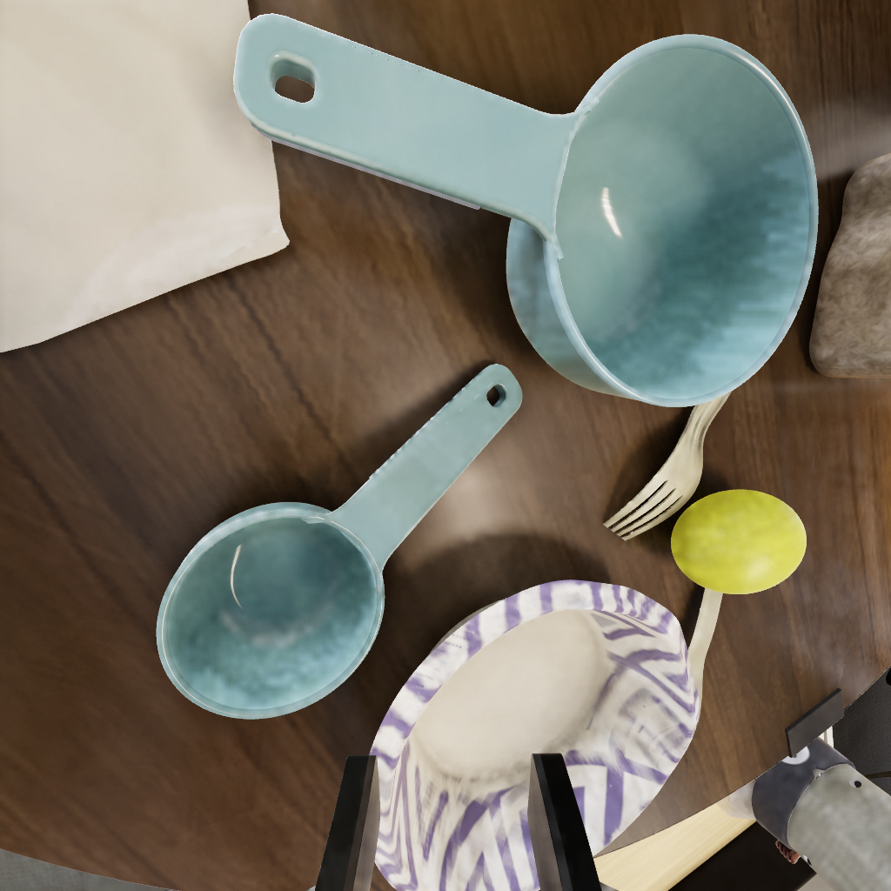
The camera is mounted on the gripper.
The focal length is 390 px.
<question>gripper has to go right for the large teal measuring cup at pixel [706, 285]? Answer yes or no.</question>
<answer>Yes.</answer>
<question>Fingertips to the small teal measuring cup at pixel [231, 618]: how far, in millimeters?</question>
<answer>88 mm.</answer>
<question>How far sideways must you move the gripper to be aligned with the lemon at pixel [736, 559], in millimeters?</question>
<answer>Right by 117 mm.</answer>
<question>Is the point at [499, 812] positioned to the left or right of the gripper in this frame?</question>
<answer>Right.</answer>
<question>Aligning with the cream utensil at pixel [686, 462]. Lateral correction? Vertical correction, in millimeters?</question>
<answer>Right by 106 mm, up by 56 mm.</answer>
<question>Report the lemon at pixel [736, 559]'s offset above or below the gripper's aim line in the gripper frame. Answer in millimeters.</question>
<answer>Up by 21 mm.</answer>
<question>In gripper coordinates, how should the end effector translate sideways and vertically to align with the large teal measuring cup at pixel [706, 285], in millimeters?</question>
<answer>Right by 96 mm, up by 128 mm.</answer>
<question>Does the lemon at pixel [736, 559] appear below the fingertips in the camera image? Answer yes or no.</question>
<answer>No.</answer>
